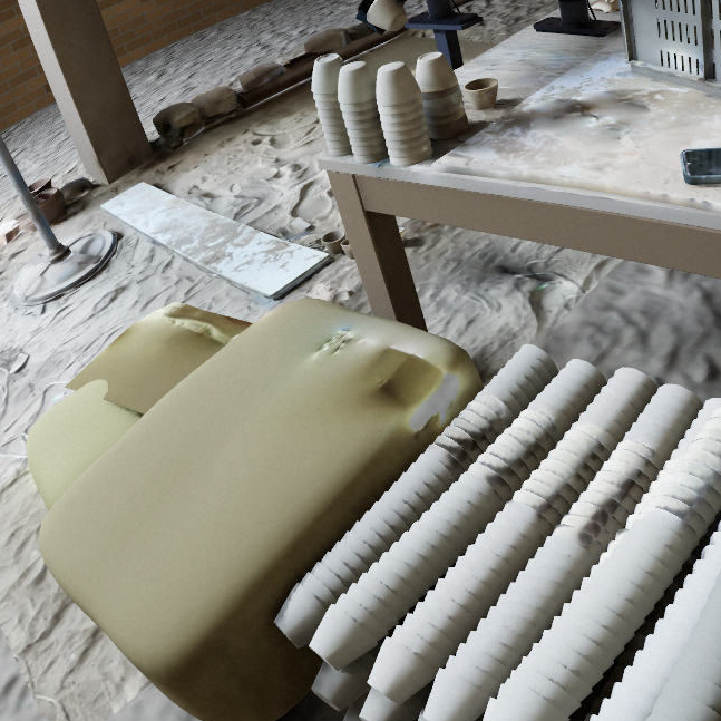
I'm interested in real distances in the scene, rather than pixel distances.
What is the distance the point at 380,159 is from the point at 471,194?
181 millimetres

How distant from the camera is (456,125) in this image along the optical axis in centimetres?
107.1

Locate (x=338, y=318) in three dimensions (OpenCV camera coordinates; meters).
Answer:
(-0.037, -0.069, 1.177)

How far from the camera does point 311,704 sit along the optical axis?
3.134 ft

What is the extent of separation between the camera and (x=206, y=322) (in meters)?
1.345

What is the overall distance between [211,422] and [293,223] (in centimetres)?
114.3

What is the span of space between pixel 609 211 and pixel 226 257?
138.8cm

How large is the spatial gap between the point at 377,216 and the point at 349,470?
472 mm

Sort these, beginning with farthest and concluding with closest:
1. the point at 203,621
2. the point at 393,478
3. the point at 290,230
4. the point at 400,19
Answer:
the point at 290,230 > the point at 400,19 > the point at 393,478 > the point at 203,621

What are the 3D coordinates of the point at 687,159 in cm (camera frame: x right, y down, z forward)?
(40.2, -24.8, 79.8)

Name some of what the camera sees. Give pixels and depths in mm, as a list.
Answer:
- long flat board (289, 261): 1898 mm
- grey pole stand (67, 268): 2263 mm

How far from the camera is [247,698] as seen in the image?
33.10 inches

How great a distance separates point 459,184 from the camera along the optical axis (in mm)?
979

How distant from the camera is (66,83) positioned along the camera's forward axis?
8.508 ft

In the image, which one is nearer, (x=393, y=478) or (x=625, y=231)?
(x=625, y=231)

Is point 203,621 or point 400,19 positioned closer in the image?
point 203,621

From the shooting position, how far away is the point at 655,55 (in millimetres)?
1020

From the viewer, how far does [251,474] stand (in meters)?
0.946
